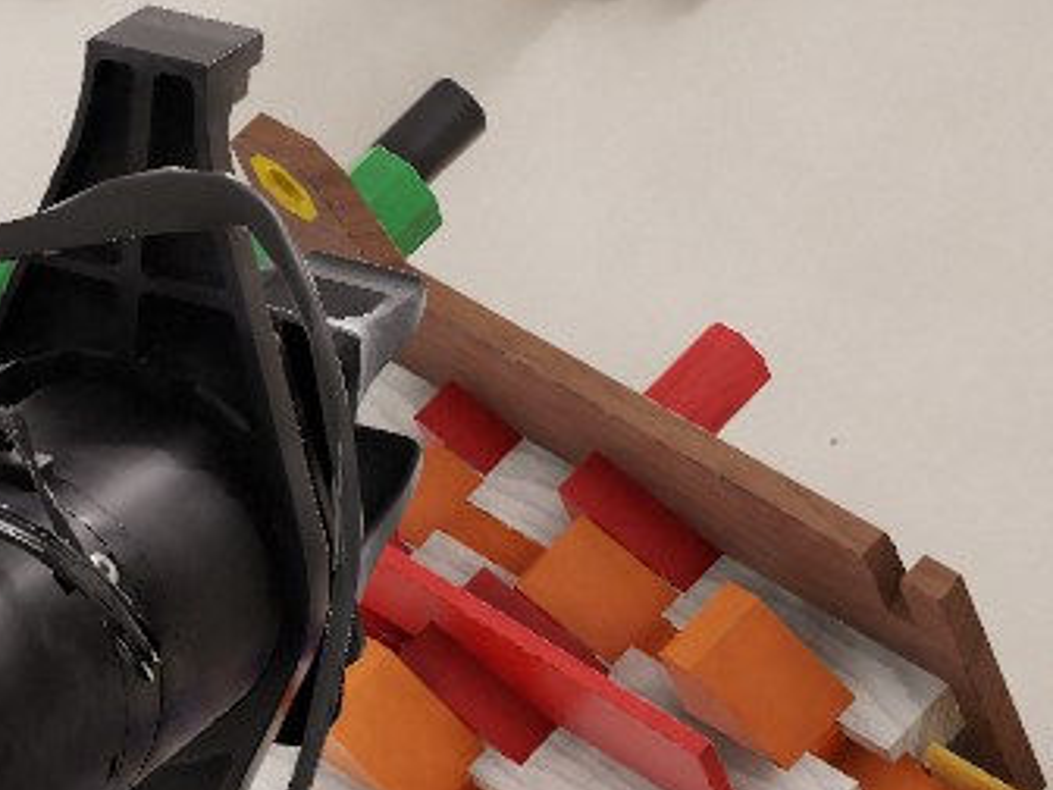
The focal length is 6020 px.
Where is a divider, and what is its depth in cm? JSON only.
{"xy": [496, 691], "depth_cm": 116.0}
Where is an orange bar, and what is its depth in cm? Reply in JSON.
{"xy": [741, 666], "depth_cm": 113.1}
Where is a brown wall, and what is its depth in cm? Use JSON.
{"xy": [850, 572], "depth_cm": 112.3}
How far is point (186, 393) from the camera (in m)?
0.89
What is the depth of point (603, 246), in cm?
134.9
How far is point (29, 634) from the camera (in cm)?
83.4
